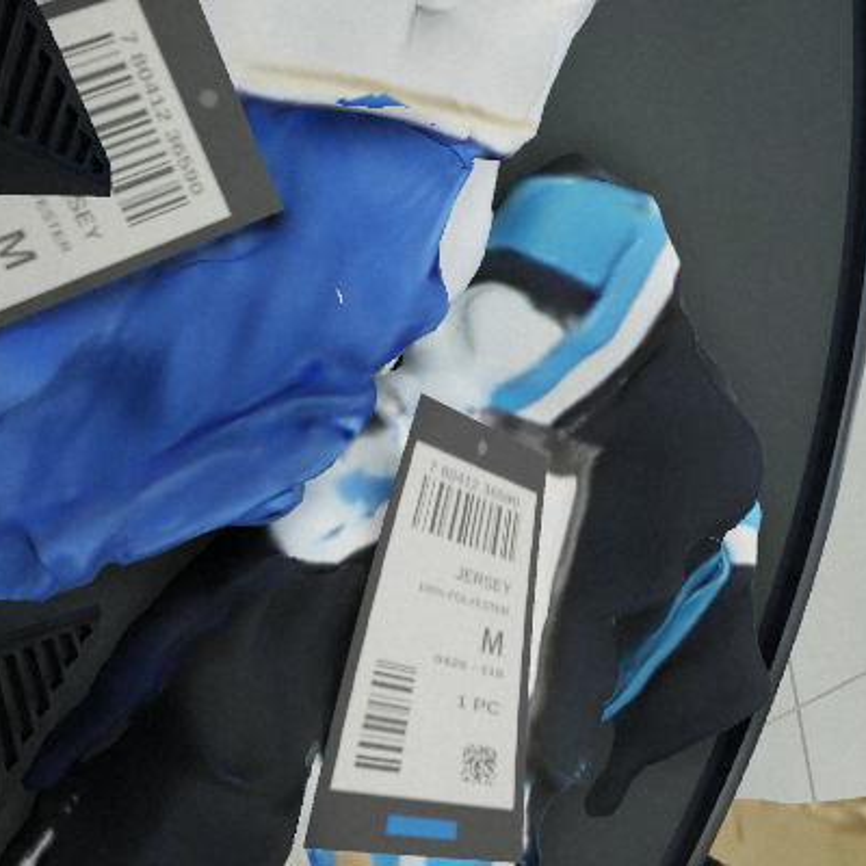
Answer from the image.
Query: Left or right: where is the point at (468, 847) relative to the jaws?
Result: right
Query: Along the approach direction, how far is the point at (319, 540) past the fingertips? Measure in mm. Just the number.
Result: 143
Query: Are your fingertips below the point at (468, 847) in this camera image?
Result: no
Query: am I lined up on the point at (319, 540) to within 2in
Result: yes
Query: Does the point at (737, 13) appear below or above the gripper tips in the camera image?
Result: above
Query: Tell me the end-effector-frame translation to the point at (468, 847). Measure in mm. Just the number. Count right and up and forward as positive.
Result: [38, -106, 163]
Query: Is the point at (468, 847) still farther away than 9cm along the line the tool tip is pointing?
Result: yes
